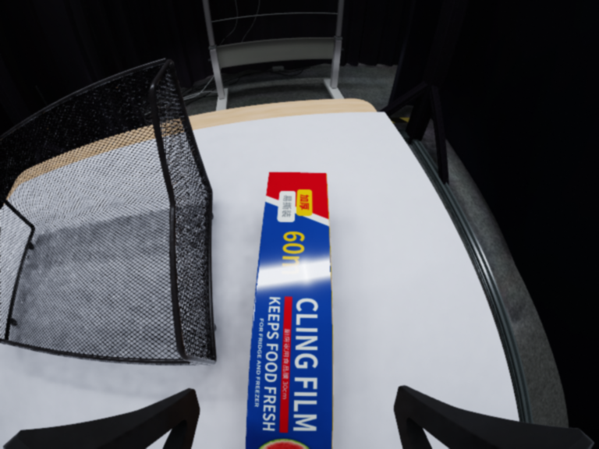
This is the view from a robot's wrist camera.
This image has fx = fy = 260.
In which direction and by how much should the end effector translate sideways to align with the black wire mesh basket at column 200, row 165 (centimetres)?

Should be 9.1 centimetres left.

In which direction and by how much should the end effector translate sideways to align with pixel column 373, row 208 (centimetres)?

Should be 8.0 centimetres right.

In which direction and by how much should the end effector translate sideways to align with pixel column 370, row 371 (centimetres)?

Should be 5.8 centimetres right.

